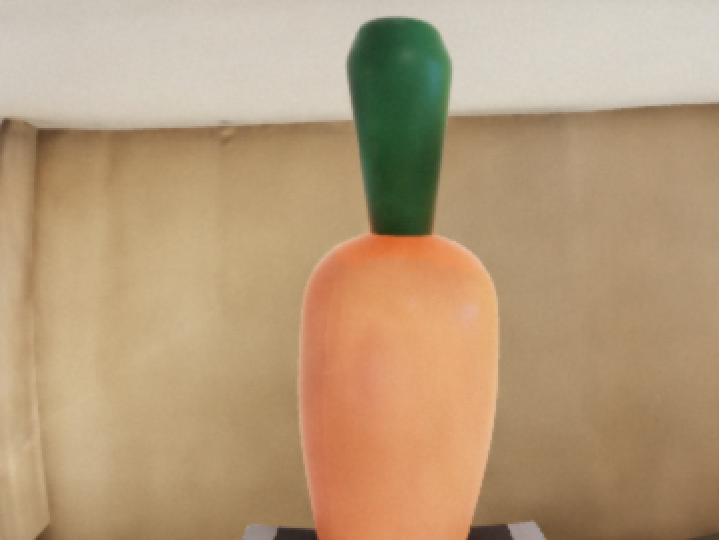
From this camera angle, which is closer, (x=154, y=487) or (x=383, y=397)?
(x=383, y=397)

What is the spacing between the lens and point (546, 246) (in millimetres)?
196

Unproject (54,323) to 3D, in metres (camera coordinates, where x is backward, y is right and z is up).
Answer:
(-0.192, -0.098, -0.020)

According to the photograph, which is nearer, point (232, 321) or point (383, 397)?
point (383, 397)

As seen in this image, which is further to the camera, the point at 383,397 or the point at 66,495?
the point at 66,495

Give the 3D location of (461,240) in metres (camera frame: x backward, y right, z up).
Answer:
(-0.196, 0.031, 0.009)

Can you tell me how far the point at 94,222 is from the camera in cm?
19.6

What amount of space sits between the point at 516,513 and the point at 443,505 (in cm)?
12.6

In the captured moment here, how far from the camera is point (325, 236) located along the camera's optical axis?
198mm

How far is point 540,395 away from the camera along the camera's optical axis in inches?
7.70

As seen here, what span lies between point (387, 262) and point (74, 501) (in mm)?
167

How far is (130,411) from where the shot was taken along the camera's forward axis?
197 mm

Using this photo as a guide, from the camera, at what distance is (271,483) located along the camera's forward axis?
0.20 meters

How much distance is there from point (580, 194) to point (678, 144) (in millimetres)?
37

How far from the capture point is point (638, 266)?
0.19m

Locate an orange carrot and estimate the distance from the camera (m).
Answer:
(381,473), 0.083 m

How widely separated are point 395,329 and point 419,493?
24 mm

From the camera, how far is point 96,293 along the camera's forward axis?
196 mm
